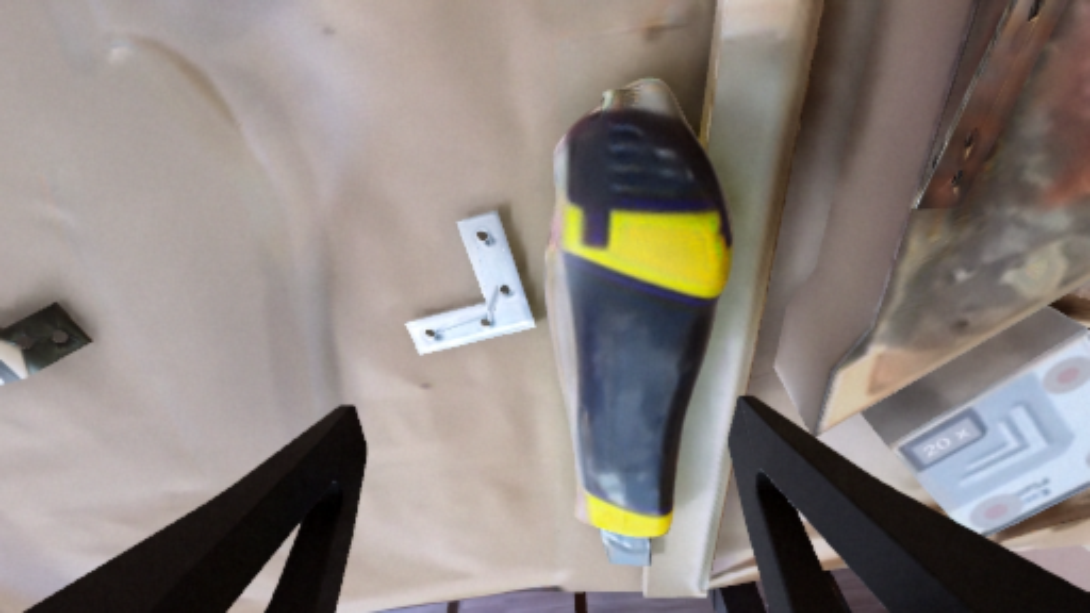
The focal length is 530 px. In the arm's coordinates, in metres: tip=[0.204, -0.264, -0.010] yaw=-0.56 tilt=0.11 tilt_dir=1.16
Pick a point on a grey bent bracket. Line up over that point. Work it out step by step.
Grey bent bracket: at (13, 369)
Spot straight below the gripper: (547, 314)
Error right in the picture ≈ -0.166 m
Error up in the picture ≈ -0.017 m
Picture right, in the arm's axes = (cos(yaw), sin(yaw)) = (cos(-0.56), sin(-0.56)) = (0.847, -0.531)
Picture up, in the arm's axes = (-sin(yaw), cos(yaw)) = (0.531, 0.847)
Move = error right · picture right + error up · picture up = -0.166 · (0.847, -0.531) + (-0.017) · (0.531, 0.847) = (-0.150, 0.074) m
New position = tip + move = (0.204, -0.264) + (-0.150, 0.074) = (0.054, -0.190) m
Distance to move = √((-0.150)² + 0.074²) = 0.167 m
Lined up before the move (within 0.02 m)? 0.167 ≥ 0.02, so no
